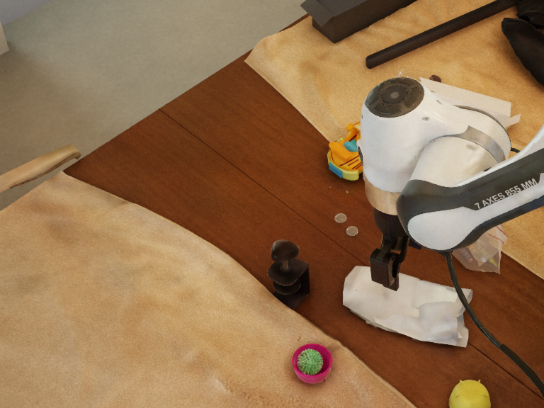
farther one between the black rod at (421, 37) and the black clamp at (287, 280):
The black rod
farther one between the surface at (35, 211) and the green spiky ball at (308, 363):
The surface at (35, 211)
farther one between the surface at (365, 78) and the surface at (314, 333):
The surface at (365, 78)
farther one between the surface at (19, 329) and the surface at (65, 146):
The surface at (65, 146)
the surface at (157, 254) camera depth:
178 cm
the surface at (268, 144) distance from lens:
196 cm
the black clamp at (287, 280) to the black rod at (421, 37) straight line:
67 cm
